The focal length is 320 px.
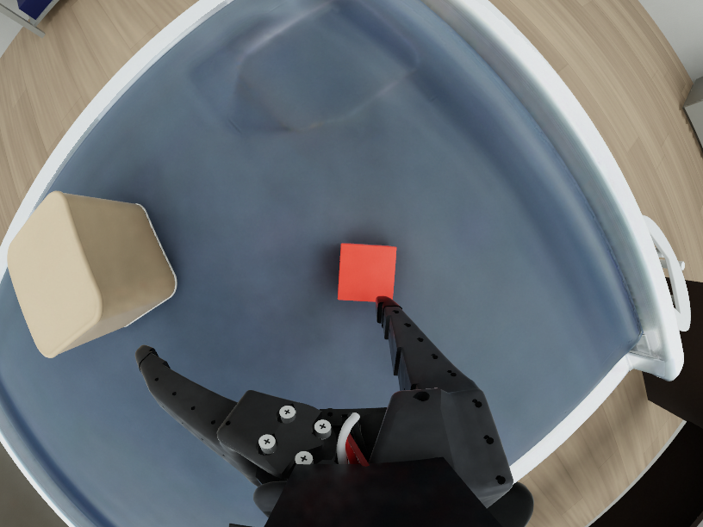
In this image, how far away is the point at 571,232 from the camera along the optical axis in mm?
195

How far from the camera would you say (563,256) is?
0.198 meters

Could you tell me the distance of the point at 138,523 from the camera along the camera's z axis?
21.2cm

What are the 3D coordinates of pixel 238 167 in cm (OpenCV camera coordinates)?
(-7.3, -6.2, 18.8)

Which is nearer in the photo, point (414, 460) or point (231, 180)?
point (414, 460)

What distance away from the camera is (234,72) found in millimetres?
183

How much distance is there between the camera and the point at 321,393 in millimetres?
201

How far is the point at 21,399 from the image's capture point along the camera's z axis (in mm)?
198

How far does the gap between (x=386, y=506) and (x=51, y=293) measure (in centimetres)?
17.8

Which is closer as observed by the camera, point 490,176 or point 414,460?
point 414,460

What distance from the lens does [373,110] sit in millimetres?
188

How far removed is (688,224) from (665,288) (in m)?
1.669

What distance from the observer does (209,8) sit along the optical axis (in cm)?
17.7

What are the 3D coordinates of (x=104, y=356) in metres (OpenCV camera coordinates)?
(-0.200, 0.079, 0.196)

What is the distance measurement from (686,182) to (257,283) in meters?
1.970

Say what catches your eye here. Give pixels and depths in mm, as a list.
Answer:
- red cube (360, 279): 165 mm
- beige container (104, 251): 129 mm

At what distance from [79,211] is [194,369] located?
0.434 feet
